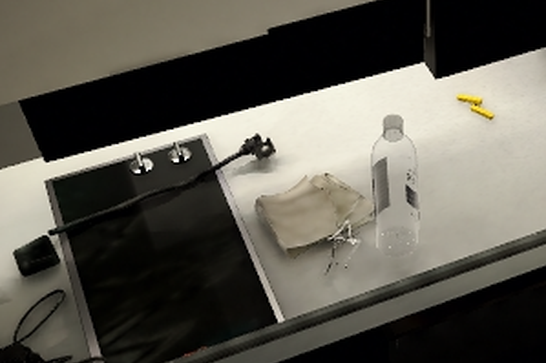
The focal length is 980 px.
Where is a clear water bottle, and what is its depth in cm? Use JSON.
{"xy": [397, 234], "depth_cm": 160.4}
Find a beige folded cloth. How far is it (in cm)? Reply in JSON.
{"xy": [305, 216], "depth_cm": 169.6}
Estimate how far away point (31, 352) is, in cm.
151.1
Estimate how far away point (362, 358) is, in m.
1.75
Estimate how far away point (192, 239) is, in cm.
168.6
